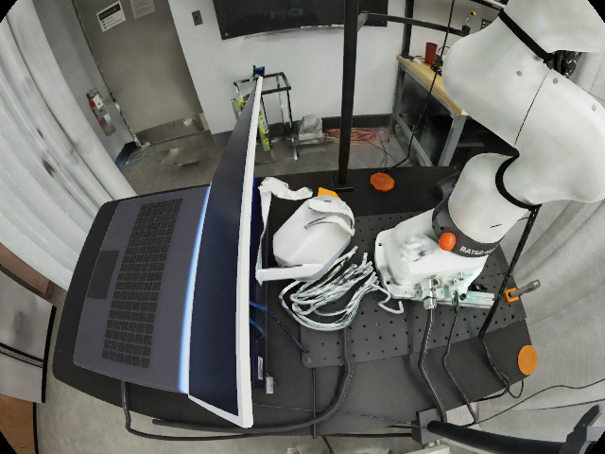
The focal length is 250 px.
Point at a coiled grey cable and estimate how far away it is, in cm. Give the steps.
Location: (340, 288)
Edge pixels: (301, 324), (377, 280)
Size in the image = √((377 − 301)² + (324 − 280)²) = 88 px
True size ≈ 15.6 cm
Distance = focal length × true size / size in the image = 250 × 15.6 / 88 = 44.3 cm
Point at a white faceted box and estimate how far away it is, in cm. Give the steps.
Location: (301, 258)
Edge pixels: (261, 231), (354, 233)
Size in the image = √((354 − 261)² + (233 − 231)²) = 93 px
True size ≈ 16.7 cm
Distance = focal length × true size / size in the image = 250 × 16.7 / 93 = 44.9 cm
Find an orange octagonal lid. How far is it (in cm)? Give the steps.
Location: (382, 180)
Edge pixels: (370, 179), (394, 185)
Size in the image = √((394 − 370)² + (185 − 179)²) = 25 px
True size ≈ 6.4 cm
Distance = focal length × true size / size in the image = 250 × 6.4 / 25 = 64.0 cm
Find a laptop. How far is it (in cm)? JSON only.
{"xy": [189, 277], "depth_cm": 37.9}
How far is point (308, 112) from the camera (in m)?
2.040
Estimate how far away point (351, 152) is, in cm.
199.9
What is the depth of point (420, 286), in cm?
40.8
